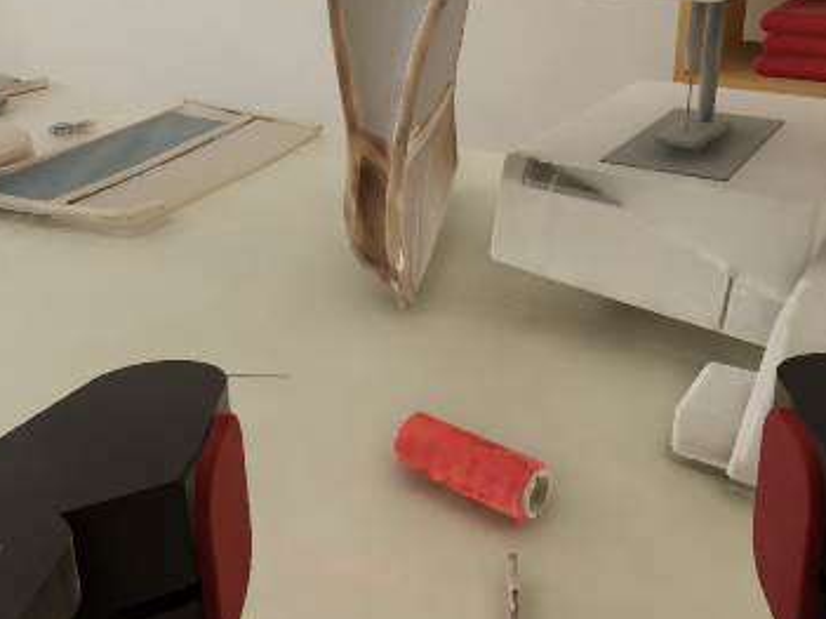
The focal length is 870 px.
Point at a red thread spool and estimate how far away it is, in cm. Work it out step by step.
Pixel: (525, 488)
Edge pixels: (395, 432), (547, 498)
Apparent size = sqrt((547 - 395)^2 + (498 - 432)^2) = 166 px
Real size ≈ 5.2 cm
Depth = focal length * real size / apparent size = 870 * 5.2 / 166 = 27.3 cm
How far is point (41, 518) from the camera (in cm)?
11.0
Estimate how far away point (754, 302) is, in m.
0.313
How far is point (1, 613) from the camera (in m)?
0.093
